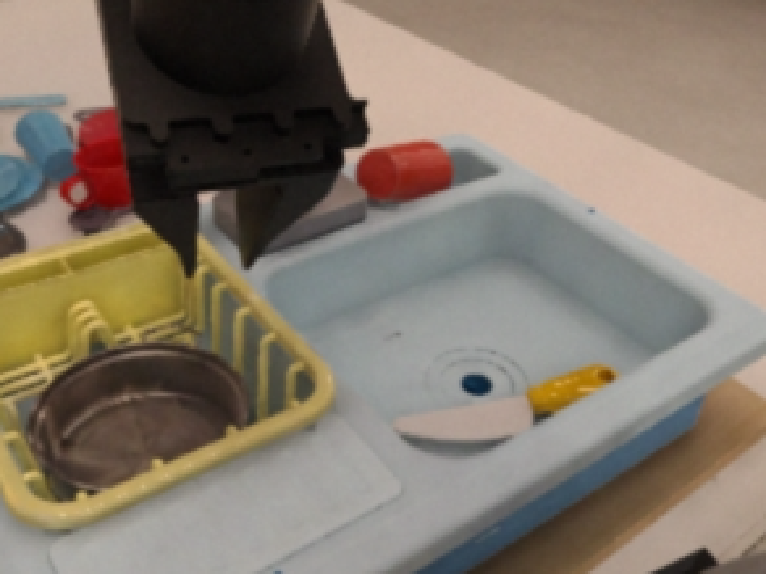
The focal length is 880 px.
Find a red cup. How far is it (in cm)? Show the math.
Location: (386, 169)
Edges: (399, 144), (409, 201)
Apparent size = sqrt((409 - 399)**2 + (201 - 144)**2) = 58 px
Physical size ~ 3.6 cm
Depth = focal length * physical size / apparent size = 880 * 3.6 / 58 = 54.6 cm
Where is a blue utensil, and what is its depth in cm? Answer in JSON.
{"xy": [45, 100], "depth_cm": 85.0}
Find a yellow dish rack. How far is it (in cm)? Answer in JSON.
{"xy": [30, 313], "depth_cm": 44.9}
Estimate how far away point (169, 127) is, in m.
0.277
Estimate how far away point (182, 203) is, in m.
0.293
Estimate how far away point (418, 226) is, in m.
0.544
